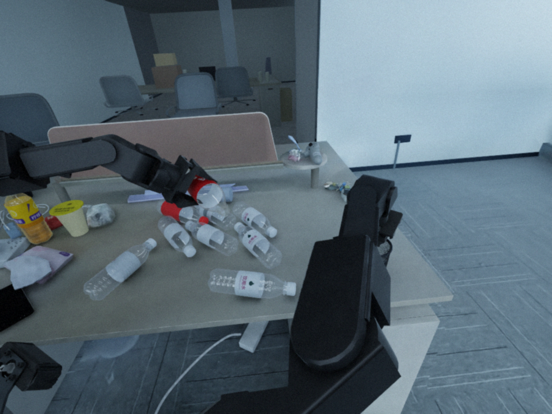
Q1. Roughly how far is point 42,193 from the white power strip located at 252,337 in the actual scene? Tell me briefly.
A1. About 118.6 cm apart.

Q2. Distance between point 340,380 and the pink tissue pack located at 28,266 please
Answer in a sentence.
A2. That's roughly 87.0 cm.

Q3. How far away does the grey cylinder located at 315,157 sit from the point where this was shot? Answer in a sentence.
A3. The depth is 98.1 cm.

